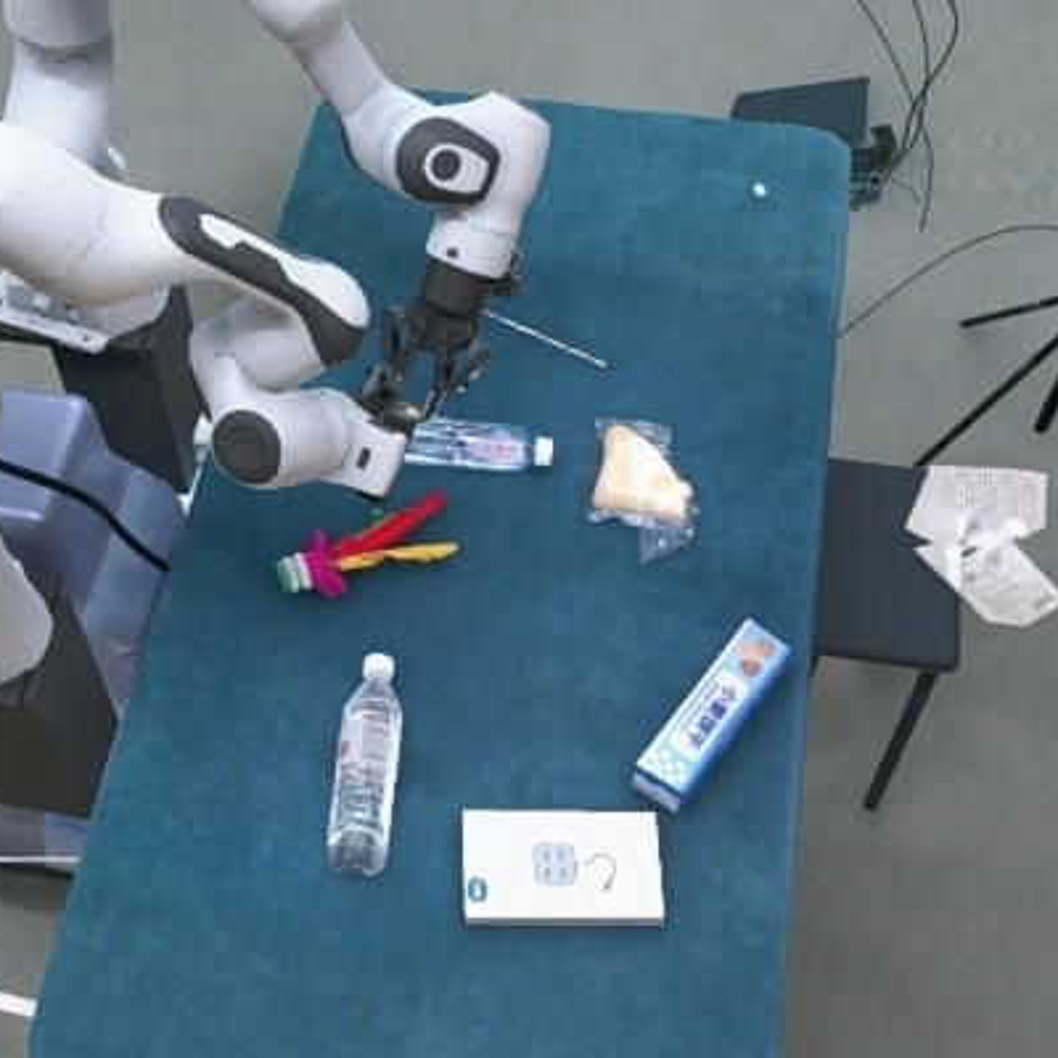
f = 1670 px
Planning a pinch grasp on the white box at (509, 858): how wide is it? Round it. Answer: 0.1 meters
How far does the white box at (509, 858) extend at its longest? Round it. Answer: 0.2 meters
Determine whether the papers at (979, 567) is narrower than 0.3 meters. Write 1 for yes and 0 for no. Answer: 1
